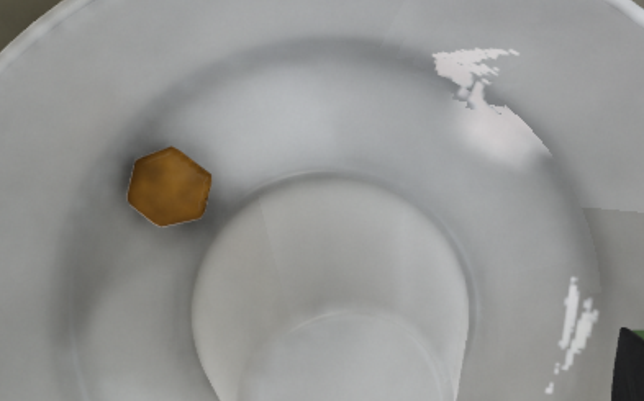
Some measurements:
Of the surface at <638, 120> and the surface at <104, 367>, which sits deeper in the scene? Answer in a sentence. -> The surface at <104, 367> is farther.
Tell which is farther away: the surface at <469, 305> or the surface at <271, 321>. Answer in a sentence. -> The surface at <469, 305> is farther.
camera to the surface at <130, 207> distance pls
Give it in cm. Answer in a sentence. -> The surface at <130, 207> sits about 23.4cm away.
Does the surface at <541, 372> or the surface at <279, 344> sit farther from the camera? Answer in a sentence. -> The surface at <541, 372>, it's more distant.
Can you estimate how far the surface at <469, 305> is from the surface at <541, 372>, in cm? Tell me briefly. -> approx 2.7cm
